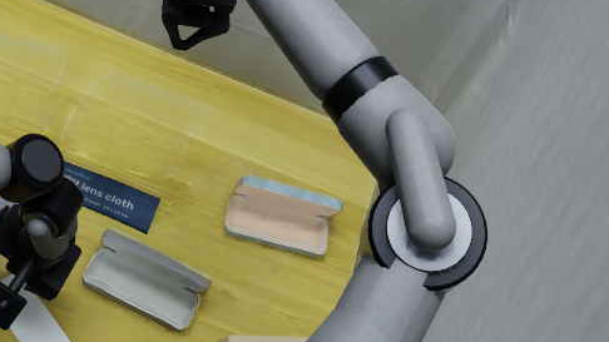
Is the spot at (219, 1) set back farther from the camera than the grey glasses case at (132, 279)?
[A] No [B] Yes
[A]
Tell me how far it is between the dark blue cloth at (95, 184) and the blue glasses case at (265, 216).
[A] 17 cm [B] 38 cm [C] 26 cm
[C]
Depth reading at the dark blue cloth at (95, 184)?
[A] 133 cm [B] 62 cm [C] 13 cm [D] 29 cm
[A]
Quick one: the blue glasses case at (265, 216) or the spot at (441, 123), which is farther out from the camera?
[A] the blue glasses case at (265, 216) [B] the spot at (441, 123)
[A]
